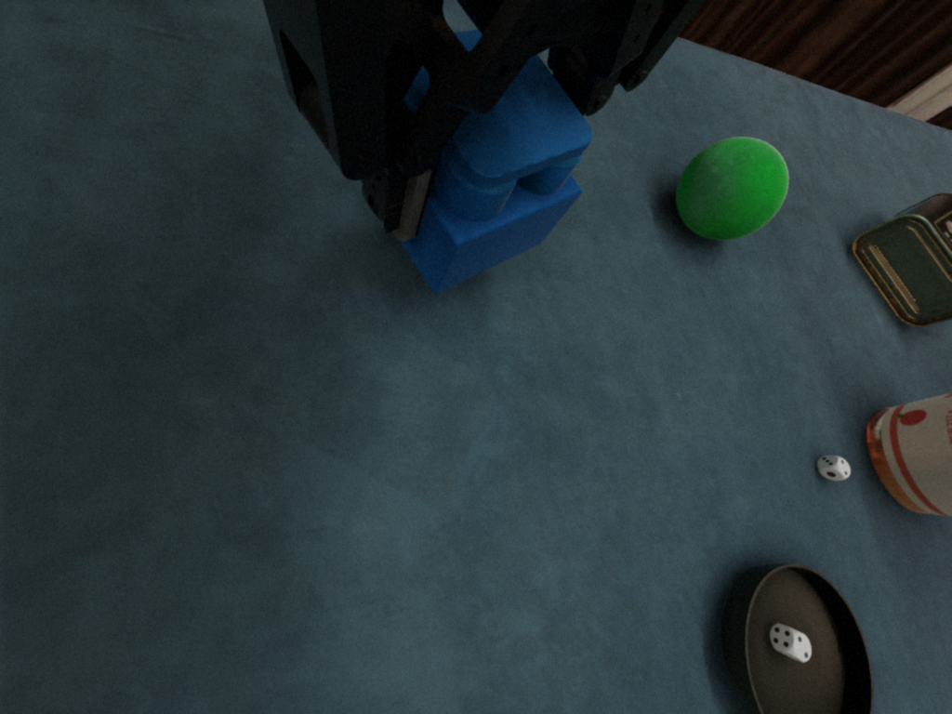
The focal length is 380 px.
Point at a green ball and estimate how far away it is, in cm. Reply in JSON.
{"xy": [708, 198], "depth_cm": 24.0}
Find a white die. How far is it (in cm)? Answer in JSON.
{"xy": [798, 647], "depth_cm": 17.8}
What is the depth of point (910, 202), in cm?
40.7
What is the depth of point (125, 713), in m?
0.119
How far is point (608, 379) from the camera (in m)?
0.215
